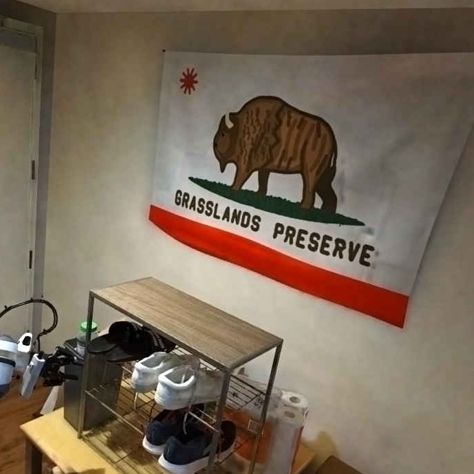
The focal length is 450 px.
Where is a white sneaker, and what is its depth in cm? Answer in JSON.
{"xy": [172, 385], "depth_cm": 132.6}
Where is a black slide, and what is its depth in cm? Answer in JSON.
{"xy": [114, 335], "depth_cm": 169.1}
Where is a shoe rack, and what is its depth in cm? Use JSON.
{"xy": [184, 310], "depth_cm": 154.4}
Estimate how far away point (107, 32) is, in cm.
241.7
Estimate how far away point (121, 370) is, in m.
1.844
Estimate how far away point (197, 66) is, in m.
2.037
